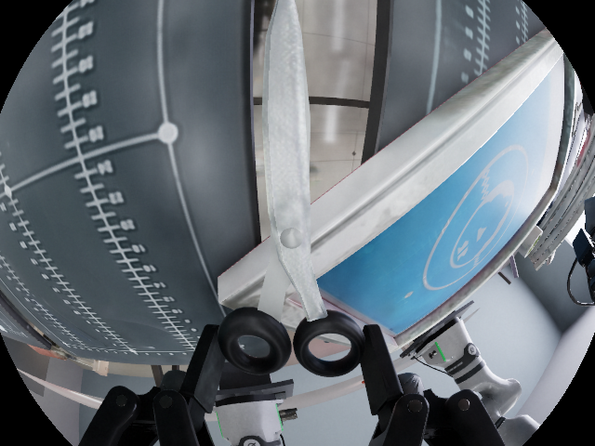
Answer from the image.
Operator: What's the distance to the black handled scissors @ x=266, y=322 from the camera position?
Robot: 77 mm
Operator: depth of the spot at x=378, y=1
Robot: 77 mm
Operator: Could you figure out which of the spot at x=261, y=229 and the spot at x=436, y=145 is farther away?
Robot: the spot at x=261, y=229
